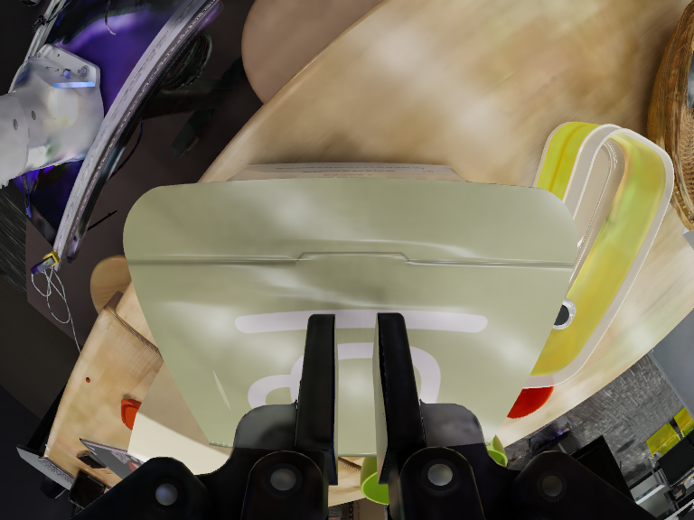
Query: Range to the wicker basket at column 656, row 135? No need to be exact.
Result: ~17 centimeters
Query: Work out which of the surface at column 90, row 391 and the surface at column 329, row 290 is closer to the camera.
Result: the surface at column 329, row 290
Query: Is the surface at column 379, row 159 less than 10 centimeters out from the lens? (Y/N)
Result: N
